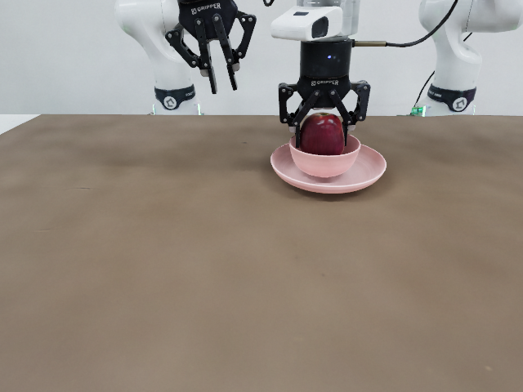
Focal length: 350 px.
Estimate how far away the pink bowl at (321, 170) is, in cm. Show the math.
Actual size ≈ 10.4 cm
Edges: (292, 157), (357, 155)
Size in the image = √((357 - 292)² + (157 - 155)²) = 65 px
Depth = focal length × actual size / size in the image = 350 × 10.4 / 65 = 56.0 cm
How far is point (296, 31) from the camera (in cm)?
44.3
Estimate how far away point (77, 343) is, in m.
0.337
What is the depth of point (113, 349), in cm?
33.0
